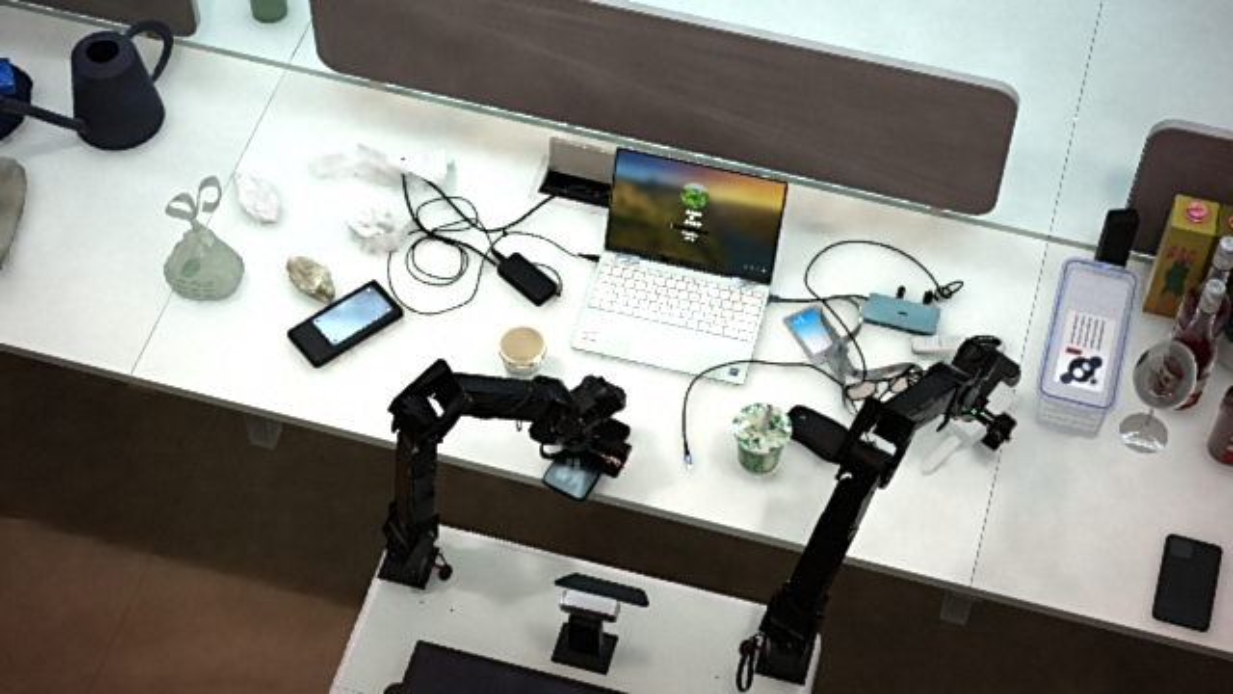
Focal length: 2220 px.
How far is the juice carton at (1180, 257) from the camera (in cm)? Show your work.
Actual size ≈ 7.8 cm
Opposite edges: (1158, 250), (1203, 265)
Apparent size = √((1203 - 1158)² + (265 - 250)²) = 47 px
Depth = focal length × actual size / apparent size = 2220 × 7.8 / 47 = 368.4 cm
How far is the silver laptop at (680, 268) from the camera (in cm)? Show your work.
Actual size ≈ 35.0 cm
Opposite edges: (659, 367), (704, 164)
Apparent size = √((704 - 659)² + (367 - 164)²) = 208 px
Depth = focal length × actual size / apparent size = 2220 × 35.0 / 208 = 373.6 cm
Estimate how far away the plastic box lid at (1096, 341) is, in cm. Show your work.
Actual size ≈ 12.9 cm
Opposite edges: (1048, 331), (1126, 348)
Apparent size = √((1126 - 1048)² + (348 - 331)²) = 80 px
Depth = focal length × actual size / apparent size = 2220 × 12.9 / 80 = 358.0 cm
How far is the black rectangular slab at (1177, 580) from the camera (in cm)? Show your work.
Actual size ≈ 8.9 cm
Opposite edges: (1158, 577), (1215, 588)
Apparent size = √((1215 - 1158)² + (588 - 577)²) = 58 px
Depth = focal length × actual size / apparent size = 2220 × 8.9 / 58 = 340.7 cm
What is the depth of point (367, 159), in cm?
394.3
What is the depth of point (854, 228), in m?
3.90
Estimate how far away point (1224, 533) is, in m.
3.54
